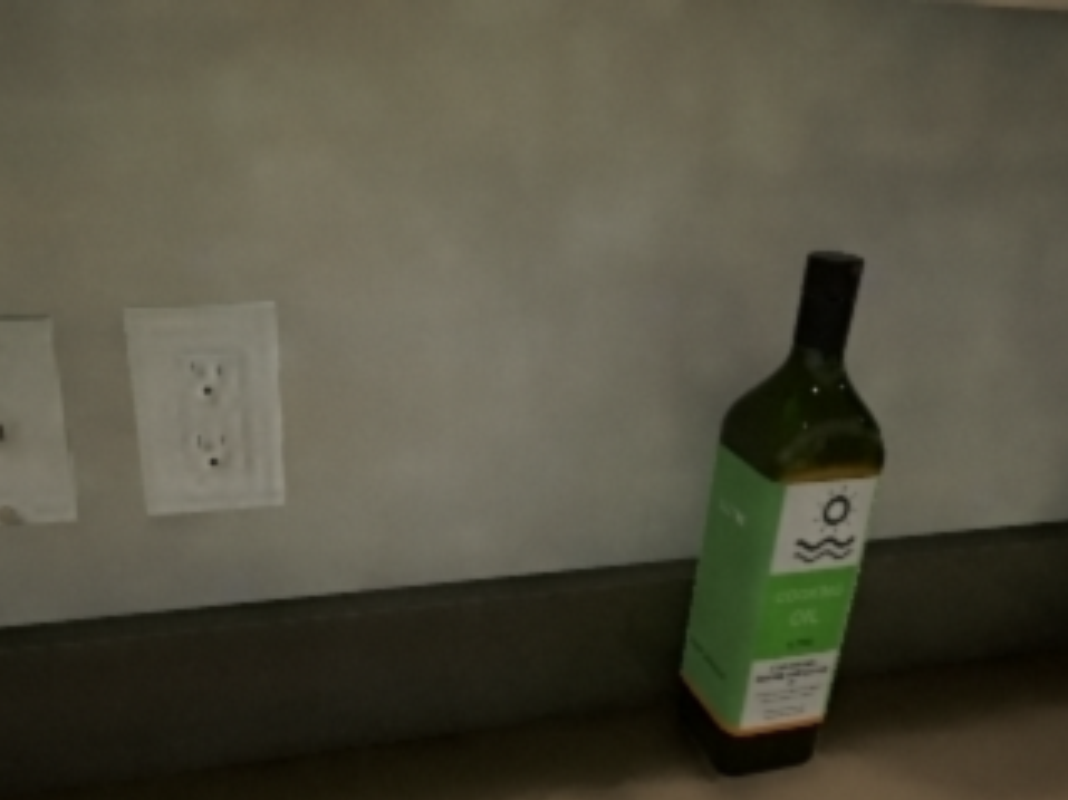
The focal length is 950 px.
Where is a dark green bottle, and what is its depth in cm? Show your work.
Location: (785, 657)
Edges: (703, 523), (863, 549)
Span in the image = sqrt((863 - 703)^2 + (549 - 523)^2) = 162 px
Real span: about 9.3 cm
Depth = focal length * real span / span in the image = 950 * 9.3 / 162 = 54.5 cm
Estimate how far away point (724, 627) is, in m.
0.58
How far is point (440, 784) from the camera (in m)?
0.59
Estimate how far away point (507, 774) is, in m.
0.60
